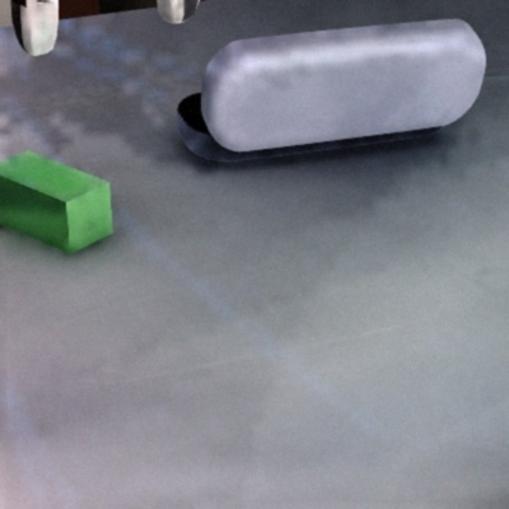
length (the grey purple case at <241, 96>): 18.4 centimeters
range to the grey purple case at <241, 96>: 71.0 centimeters
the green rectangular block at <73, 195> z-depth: 66.2 centimeters
